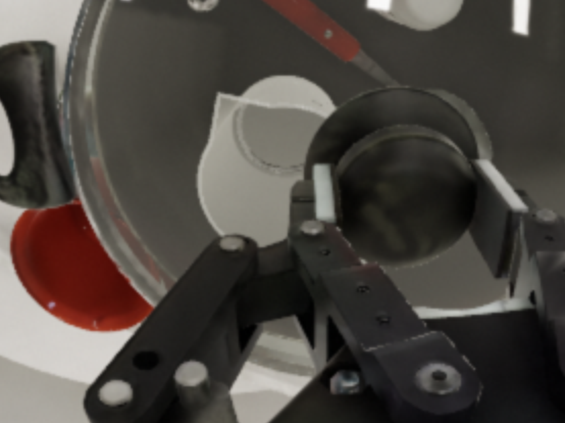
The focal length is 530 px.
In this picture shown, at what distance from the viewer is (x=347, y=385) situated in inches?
3.34

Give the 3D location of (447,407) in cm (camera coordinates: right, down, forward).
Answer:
(2.2, 2.7, 6.7)

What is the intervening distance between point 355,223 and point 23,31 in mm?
264

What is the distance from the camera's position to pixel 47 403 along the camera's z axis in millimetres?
622

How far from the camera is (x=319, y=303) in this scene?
0.340 feet

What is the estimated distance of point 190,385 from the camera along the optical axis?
0.083 m

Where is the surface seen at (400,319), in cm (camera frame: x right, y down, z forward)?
(2.0, 1.9, 8.8)

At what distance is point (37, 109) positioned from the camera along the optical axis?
0.702ft

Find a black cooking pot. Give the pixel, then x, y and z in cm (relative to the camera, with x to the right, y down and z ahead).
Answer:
(35, 103), at (-10.9, -4.4, 21.3)

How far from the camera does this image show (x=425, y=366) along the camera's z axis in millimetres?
73

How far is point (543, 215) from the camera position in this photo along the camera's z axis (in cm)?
12.0

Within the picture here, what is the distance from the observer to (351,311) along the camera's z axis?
91 mm

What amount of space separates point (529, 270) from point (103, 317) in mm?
264
